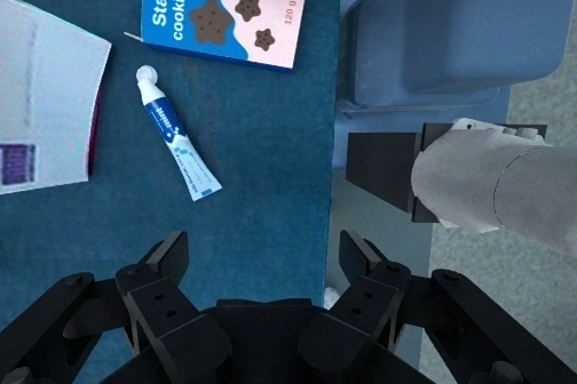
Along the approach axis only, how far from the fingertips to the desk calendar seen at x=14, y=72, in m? Estimated 0.162 m.
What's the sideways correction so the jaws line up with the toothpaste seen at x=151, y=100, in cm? 16.1 cm to the left.
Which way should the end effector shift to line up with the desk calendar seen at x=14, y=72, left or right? For the desk calendar seen at x=14, y=72, it's left.
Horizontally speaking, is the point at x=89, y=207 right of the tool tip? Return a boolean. false
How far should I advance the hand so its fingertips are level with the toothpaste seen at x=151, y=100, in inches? 9.8 in ahead.
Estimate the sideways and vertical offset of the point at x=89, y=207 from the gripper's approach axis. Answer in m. It's 0.292 m to the left and 0.066 m down in the gripper's frame.
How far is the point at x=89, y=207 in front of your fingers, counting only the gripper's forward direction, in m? About 0.278 m.
